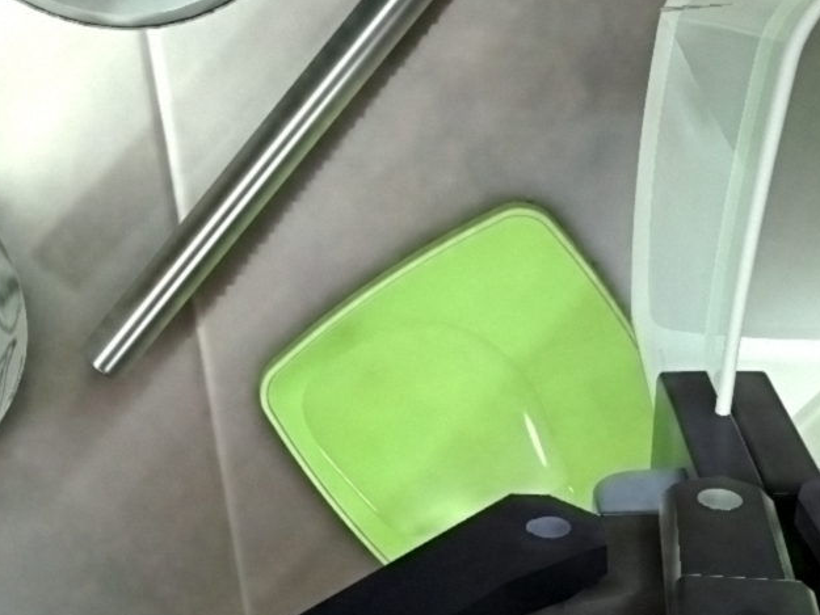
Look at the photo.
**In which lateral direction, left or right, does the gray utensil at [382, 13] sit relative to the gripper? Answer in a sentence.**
Relative to the end effector, the gray utensil at [382, 13] falls on the left.

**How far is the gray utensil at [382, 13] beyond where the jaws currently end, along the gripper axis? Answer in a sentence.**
Along where the gripper points, the separation between its tips and the gray utensil at [382, 13] is 166 millimetres.

